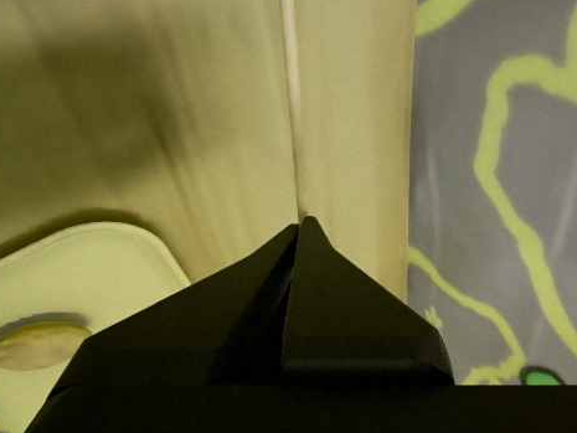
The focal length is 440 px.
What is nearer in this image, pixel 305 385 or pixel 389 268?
pixel 305 385

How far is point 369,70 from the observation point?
244mm

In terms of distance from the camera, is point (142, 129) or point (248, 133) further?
point (248, 133)

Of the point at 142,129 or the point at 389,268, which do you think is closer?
the point at 142,129

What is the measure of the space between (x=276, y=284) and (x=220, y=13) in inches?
5.79

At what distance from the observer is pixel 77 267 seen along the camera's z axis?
22.9 centimetres

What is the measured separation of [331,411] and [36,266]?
0.681 ft

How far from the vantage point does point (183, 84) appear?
204 millimetres

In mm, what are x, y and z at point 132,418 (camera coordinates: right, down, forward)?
(-16, 22, 51)

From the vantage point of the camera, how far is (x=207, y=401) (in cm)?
5.1

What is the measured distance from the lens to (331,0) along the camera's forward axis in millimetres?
211

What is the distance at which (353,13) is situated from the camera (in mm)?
220

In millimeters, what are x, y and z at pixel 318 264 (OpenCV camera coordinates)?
(6, 9, 80)

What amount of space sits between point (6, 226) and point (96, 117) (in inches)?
2.41

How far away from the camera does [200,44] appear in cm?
19.7

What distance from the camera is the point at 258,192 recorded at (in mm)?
257

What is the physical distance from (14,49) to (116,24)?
3.6cm

